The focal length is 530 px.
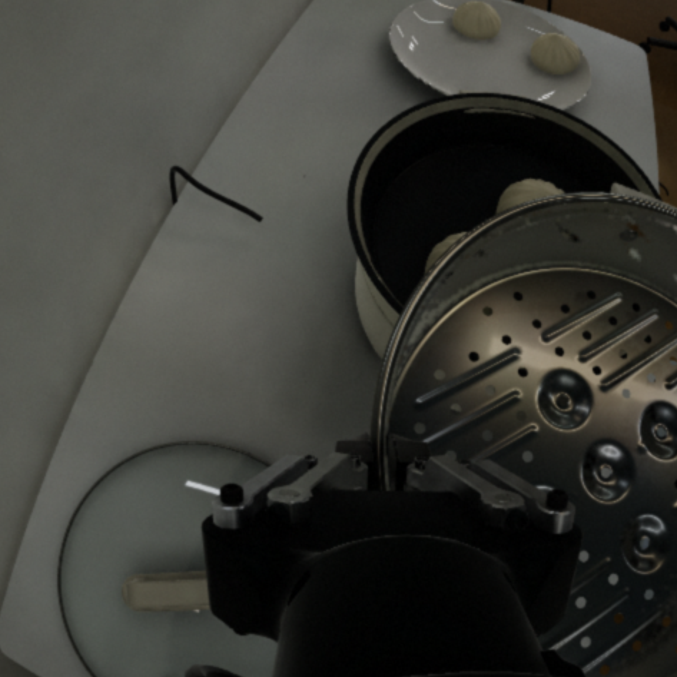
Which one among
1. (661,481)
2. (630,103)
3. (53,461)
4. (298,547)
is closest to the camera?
(298,547)

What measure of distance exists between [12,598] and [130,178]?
0.461m

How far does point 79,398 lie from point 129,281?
0.482ft

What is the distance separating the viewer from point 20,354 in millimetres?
415

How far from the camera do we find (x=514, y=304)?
327 mm

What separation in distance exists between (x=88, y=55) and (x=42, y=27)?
0.212 ft

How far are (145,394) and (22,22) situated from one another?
369 millimetres

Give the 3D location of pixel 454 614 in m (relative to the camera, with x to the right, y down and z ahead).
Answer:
(0.017, 0.039, 0.066)

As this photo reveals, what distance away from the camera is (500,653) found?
0.193ft

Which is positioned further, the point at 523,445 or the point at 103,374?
the point at 103,374

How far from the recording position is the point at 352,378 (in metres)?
0.518

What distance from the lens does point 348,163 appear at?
629 millimetres

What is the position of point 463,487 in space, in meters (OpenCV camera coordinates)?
(0.033, 0.040, 0.134)

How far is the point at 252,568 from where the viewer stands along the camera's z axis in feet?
0.342

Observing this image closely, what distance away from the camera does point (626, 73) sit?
730mm

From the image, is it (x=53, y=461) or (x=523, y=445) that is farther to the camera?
(x=53, y=461)

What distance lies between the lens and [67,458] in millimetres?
487

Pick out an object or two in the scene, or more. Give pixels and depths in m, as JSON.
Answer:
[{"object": "white baozi", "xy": [473, 19], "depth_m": 0.704}]
